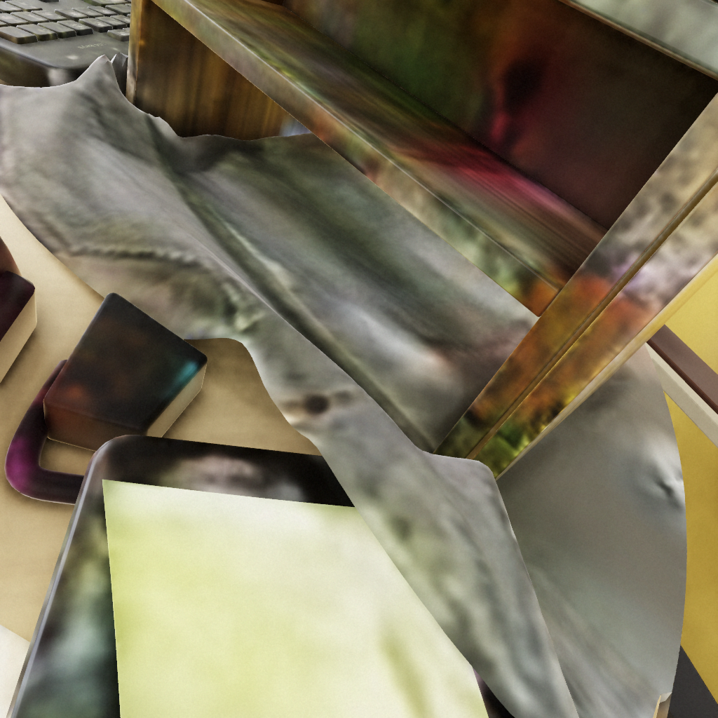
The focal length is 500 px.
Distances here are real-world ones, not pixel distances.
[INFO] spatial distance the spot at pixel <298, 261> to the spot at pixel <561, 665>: 22.6 cm.
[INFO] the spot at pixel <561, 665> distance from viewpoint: 15.7 cm.
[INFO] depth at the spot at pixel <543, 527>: 21.4 cm.
